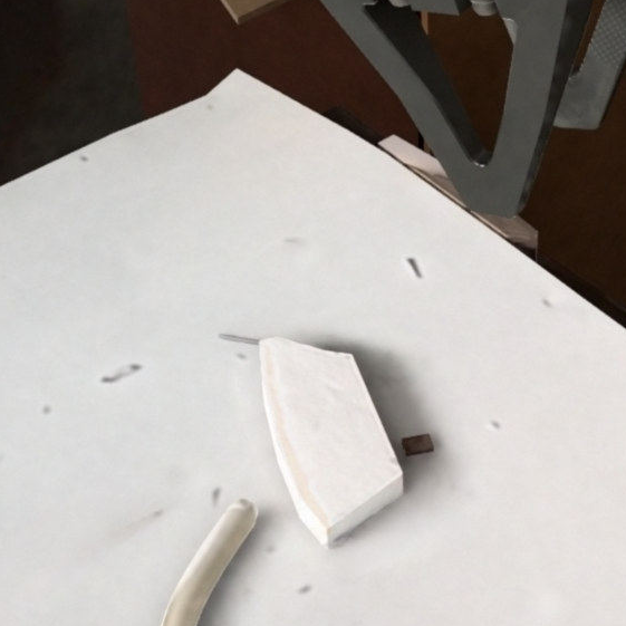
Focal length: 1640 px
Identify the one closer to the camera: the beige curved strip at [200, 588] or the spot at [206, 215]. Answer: Looks like the beige curved strip at [200, 588].
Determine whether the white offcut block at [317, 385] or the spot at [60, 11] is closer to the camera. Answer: The white offcut block at [317, 385] is closer.
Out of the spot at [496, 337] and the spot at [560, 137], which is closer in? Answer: It looks like the spot at [496, 337] is nearer.
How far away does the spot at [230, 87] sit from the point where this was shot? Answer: Estimated at 641 mm.
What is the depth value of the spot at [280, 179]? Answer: Its depth is about 599 mm.
